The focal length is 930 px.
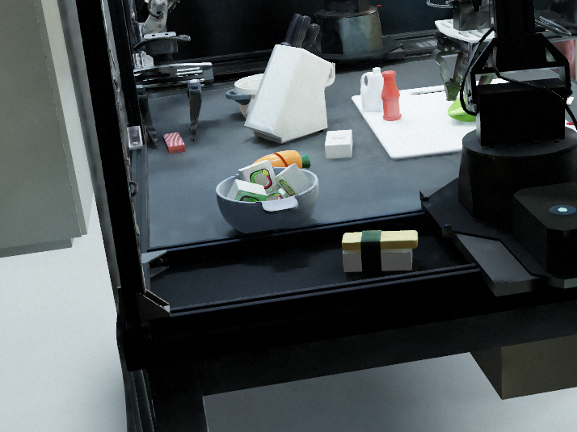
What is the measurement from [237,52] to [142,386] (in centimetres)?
109.7

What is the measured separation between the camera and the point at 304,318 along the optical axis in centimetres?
87.8

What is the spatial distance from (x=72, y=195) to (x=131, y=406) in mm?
2248

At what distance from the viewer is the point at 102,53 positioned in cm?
78.1

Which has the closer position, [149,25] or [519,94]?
[519,94]

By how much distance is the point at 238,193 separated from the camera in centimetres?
106.1

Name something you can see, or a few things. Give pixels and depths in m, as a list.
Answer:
- white knife block [288,76]: 1.387 m
- omelette sushi [367,264]: 0.955 m
- grey pot [248,218]: 1.036 m
- red bottle [393,114]: 1.442 m

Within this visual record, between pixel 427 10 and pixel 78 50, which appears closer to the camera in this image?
pixel 78 50

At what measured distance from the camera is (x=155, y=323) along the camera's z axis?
864mm

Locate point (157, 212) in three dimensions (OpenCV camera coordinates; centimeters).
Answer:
(-16.8, -0.4, 118.4)

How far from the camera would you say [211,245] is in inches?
40.08

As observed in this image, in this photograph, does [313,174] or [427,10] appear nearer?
[313,174]

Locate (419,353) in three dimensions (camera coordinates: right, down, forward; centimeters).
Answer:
(13.5, 14.2, 95.3)

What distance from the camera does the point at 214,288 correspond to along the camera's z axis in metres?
0.96

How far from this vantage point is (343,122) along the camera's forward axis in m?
1.49

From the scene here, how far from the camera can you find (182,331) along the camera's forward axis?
0.87 metres

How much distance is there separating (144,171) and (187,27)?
30.61 inches

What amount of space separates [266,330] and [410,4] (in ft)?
4.44
